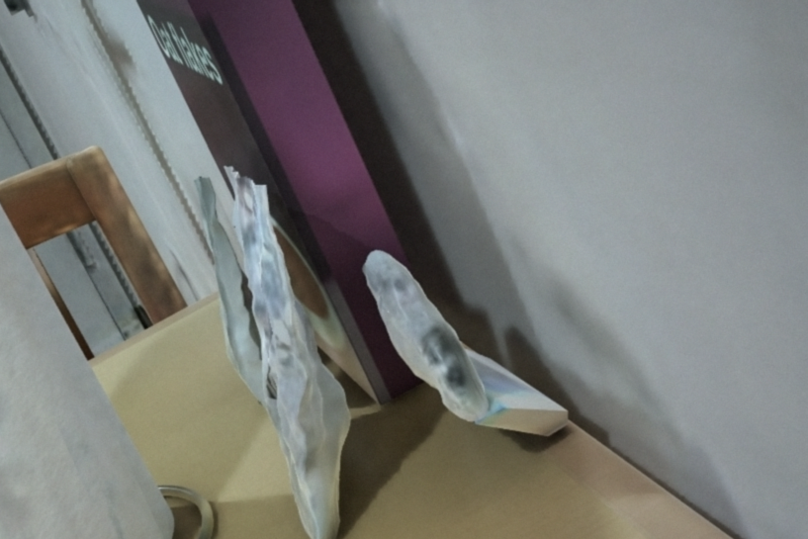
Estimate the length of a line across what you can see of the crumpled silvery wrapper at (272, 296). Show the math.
Real span ~ 18.5 cm
Endpoints: (233, 167), (338, 506)
Span in the image = sqrt((338 - 233)**2 + (506 - 167)**2) = 355 px
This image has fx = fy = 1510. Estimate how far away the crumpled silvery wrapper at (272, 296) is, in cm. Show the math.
Depth = focal length * real span / span in the image = 1510 * 18.5 / 355 = 78.7 cm
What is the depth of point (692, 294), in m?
0.597
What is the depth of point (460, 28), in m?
0.677
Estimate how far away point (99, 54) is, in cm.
182.0
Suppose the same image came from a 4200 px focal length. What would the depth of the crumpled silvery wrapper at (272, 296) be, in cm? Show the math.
Depth = focal length * real span / span in the image = 4200 * 18.5 / 355 = 218.9 cm
